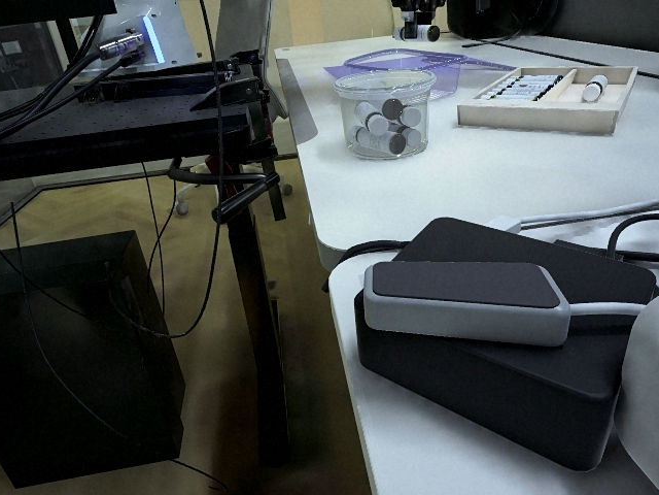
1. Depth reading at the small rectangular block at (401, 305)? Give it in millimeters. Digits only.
201
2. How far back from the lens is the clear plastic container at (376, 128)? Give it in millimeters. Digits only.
523
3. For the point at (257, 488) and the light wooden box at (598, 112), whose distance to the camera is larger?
point at (257, 488)
